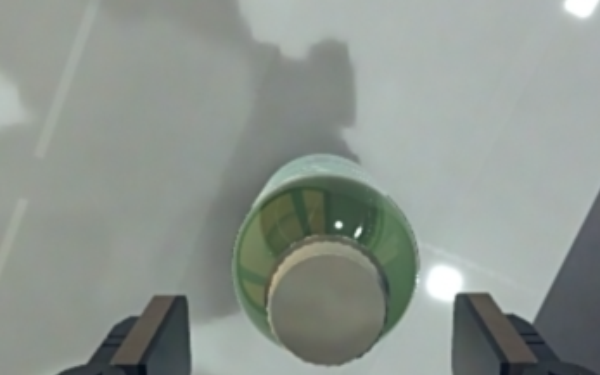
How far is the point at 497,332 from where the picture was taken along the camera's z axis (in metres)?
0.13

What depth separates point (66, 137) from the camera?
1.043 feet

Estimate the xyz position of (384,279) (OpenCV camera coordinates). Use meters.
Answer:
(0.022, 0.024, 0.176)

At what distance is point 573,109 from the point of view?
311 millimetres

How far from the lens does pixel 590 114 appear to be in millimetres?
312

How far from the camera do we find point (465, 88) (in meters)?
0.31

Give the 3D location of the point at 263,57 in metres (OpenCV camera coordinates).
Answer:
(-0.017, -0.059, 0.312)

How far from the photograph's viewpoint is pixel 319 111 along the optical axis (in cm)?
31.4

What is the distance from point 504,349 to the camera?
120 mm

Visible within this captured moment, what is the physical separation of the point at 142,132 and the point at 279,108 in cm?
6.5

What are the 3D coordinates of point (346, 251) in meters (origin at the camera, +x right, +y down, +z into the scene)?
(0.011, 0.016, 0.167)

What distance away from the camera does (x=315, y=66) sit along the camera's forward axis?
0.31 metres

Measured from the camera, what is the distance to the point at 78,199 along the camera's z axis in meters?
0.32
